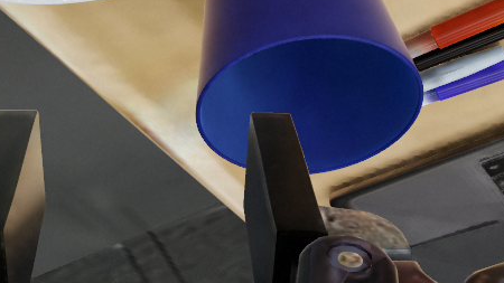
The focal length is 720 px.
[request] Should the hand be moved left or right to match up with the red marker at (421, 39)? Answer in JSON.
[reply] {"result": "right"}
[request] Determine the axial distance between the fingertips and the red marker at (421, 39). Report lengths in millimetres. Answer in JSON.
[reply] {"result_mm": 221}
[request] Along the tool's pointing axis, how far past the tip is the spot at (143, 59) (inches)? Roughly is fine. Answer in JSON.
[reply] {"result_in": 9}
